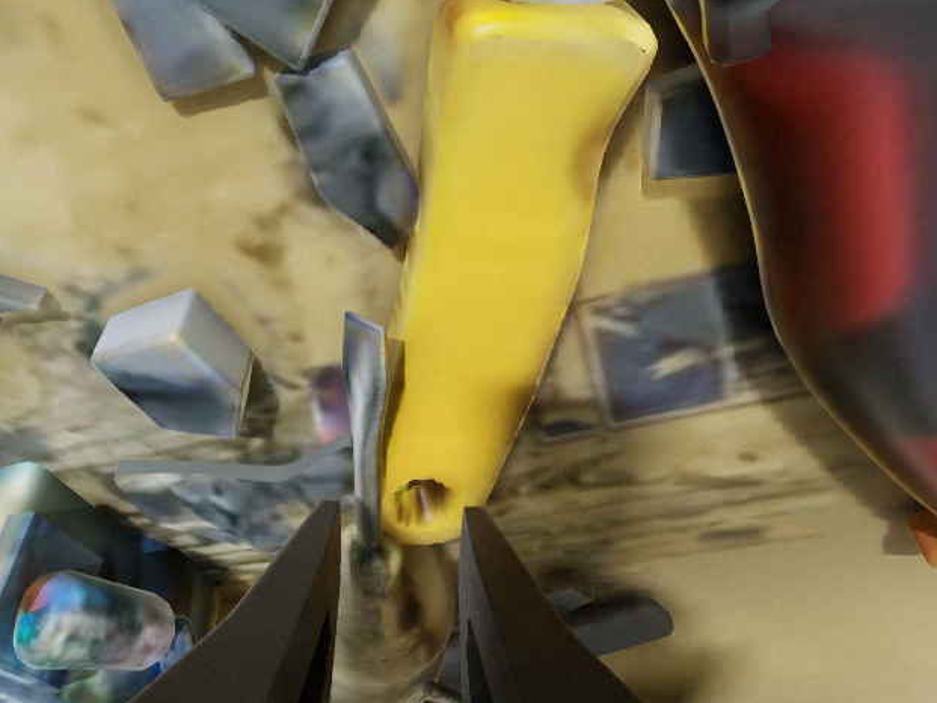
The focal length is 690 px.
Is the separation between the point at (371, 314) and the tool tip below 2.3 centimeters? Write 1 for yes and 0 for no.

0

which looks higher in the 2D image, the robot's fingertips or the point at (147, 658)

the robot's fingertips

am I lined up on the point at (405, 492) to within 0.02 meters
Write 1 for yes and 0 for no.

1

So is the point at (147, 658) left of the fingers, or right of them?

left

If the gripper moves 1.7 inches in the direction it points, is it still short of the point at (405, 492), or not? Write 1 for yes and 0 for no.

0

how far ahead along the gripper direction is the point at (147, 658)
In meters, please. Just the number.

0.008

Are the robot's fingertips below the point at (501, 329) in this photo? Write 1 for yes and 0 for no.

1

